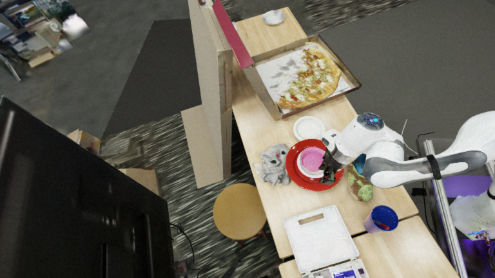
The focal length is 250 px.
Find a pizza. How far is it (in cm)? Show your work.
Pixel: (318, 79)
Opposite edges: (295, 77), (329, 95)
Size in the image = √((329 − 295)² + (95 − 77)²) = 38 px
Physical size ≈ 21.9 cm
Depth = focal length × physical size ÷ size in the image = 250 × 21.9 ÷ 38 = 144.1 cm
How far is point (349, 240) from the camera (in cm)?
97.1
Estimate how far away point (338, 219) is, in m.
1.020
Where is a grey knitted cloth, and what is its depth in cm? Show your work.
Pixel: (270, 172)
Opposite edges: (252, 165), (285, 164)
Size in the image = √((285 − 252)² + (165 − 164)²) = 33 px
Physical size ≈ 15.5 cm
Depth = focal length × physical size ÷ size in the image = 250 × 15.5 ÷ 33 = 117.4 cm
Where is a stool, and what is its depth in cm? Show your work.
Pixel: (237, 221)
Opposite edges: (230, 186), (246, 239)
Size in the image = √((246 − 230)² + (239 − 186)²) = 55 px
Physical size ≈ 31.7 cm
Depth = focal length × physical size ÷ size in the image = 250 × 31.7 ÷ 55 = 144.1 cm
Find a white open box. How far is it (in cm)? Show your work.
Pixel: (317, 253)
Opposite edges: (295, 259), (352, 240)
Size in the image = √((352 − 295)² + (259 − 240)²) = 60 px
Physical size ≈ 23.2 cm
Depth = focal length × physical size ÷ size in the image = 250 × 23.2 ÷ 60 = 96.7 cm
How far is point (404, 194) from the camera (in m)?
1.039
